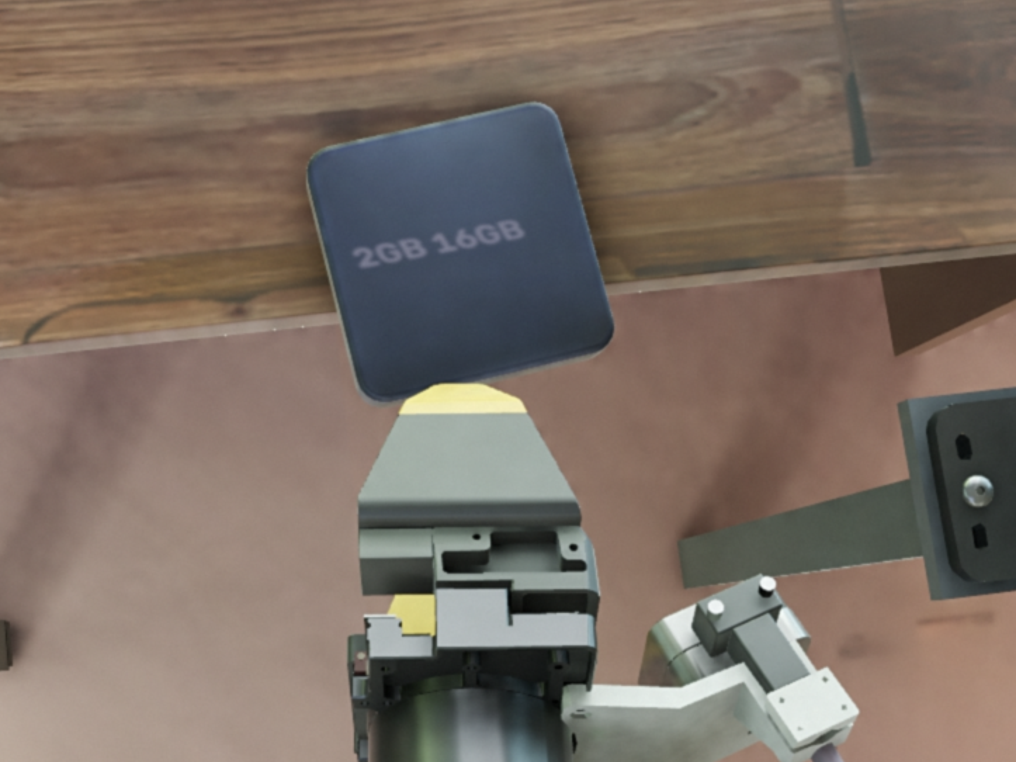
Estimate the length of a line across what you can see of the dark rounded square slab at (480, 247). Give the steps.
Physical size ~ 10.5 cm
Opposite edges: (330, 284), (587, 221)
Size in pixels = sqrt((587 - 330)**2 + (284 - 221)**2) = 265 px
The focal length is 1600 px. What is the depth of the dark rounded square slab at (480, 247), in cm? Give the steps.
Distance from the camera = focal length * physical size / size in pixels = 1600 * 10.5 / 265 = 63.4 cm
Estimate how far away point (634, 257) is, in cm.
65.4
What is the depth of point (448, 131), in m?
0.635
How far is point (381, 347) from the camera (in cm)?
61.9
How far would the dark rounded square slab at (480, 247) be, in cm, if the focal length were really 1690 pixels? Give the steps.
Distance from the camera = focal length * physical size / size in pixels = 1690 * 10.5 / 265 = 67.0 cm
